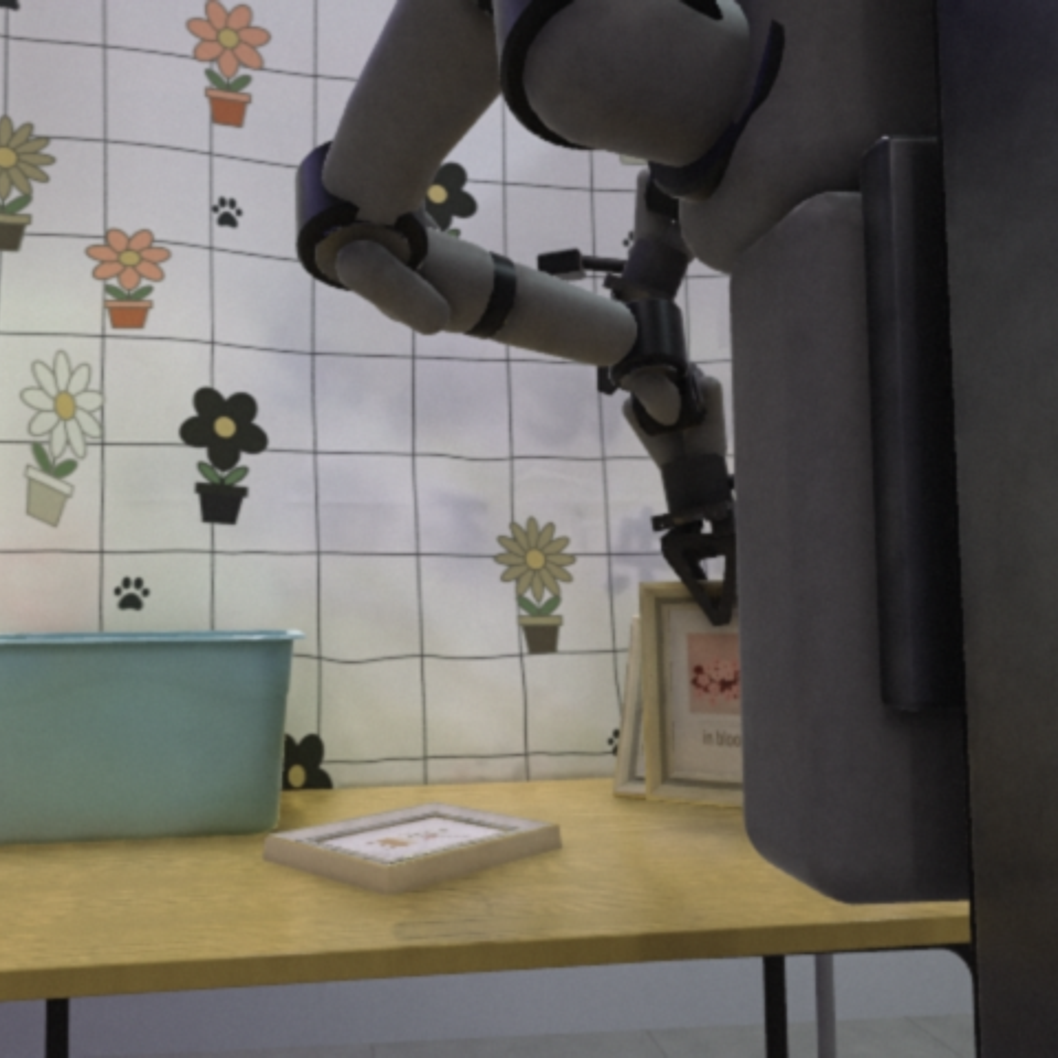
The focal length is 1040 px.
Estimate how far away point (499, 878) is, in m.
0.76
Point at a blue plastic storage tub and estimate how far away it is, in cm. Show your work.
Location: (181, 704)
Endpoints: (121, 632), (124, 841)
Apparent span = √((124 - 121)² + (841 - 632)²) = 209 px
Actual span ≈ 17.9 cm
Depth = focal length · actual span / apparent span = 1040 · 17.9 / 209 = 89.1 cm
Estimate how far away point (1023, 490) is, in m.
0.33
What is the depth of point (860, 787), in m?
0.40
